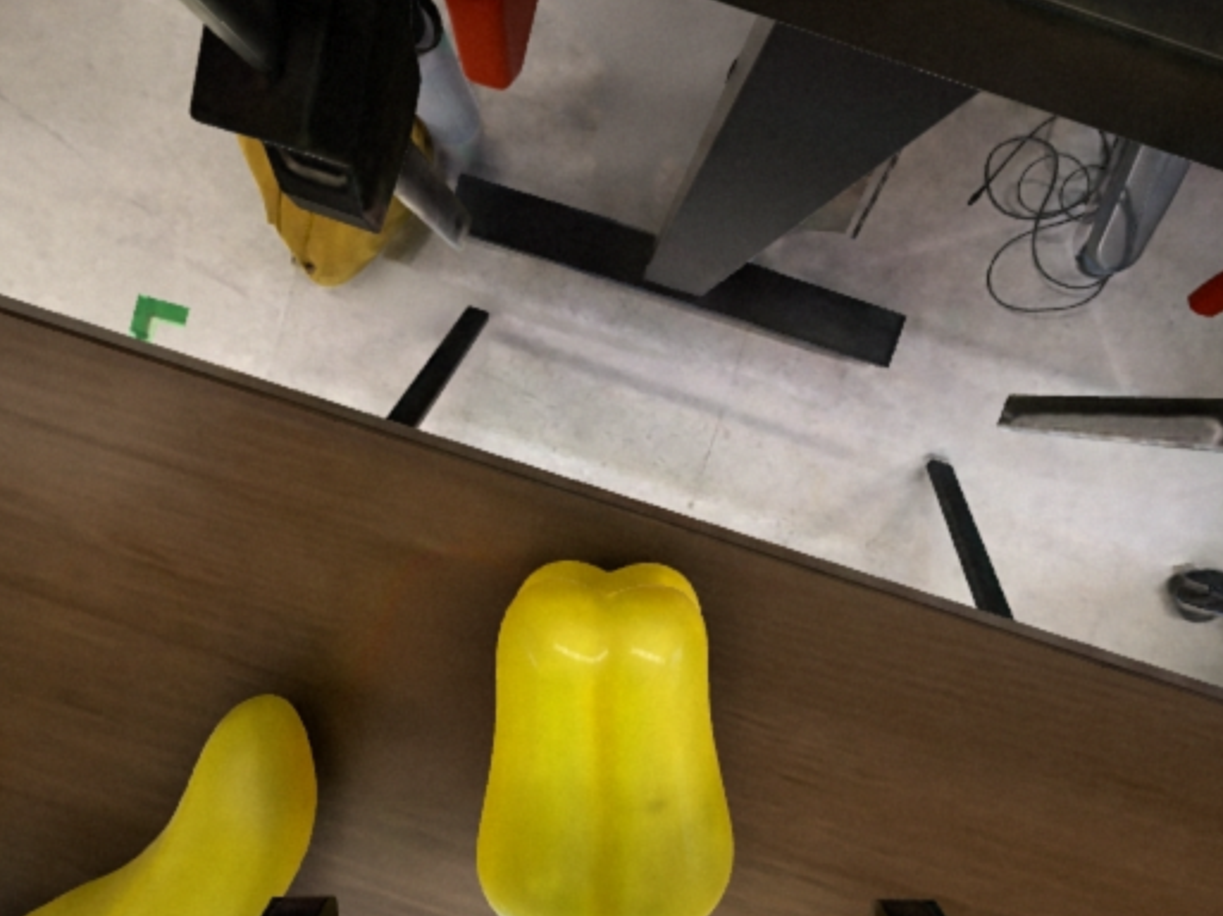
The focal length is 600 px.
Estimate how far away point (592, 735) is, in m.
0.096
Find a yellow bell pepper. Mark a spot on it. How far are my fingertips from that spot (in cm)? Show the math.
Where the fingertips would meet: pixel (599, 912), depth ≈ 8.3 cm
Yellow bell pepper: pixel (599, 652), depth ≈ 9.7 cm
Ahead = object depth - fingertip depth = 9.7 - 8.3 = 1.4 cm
Right of the fingertips ≈ 0.0 cm
Down from the fingertips ≈ -3.1 cm
Distance = √(ahead² + right² + down²) = √(1.4² + 0.0² + (-3.1)²) = 3.4 cm
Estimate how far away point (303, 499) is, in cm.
13.0
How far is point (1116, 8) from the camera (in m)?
0.067
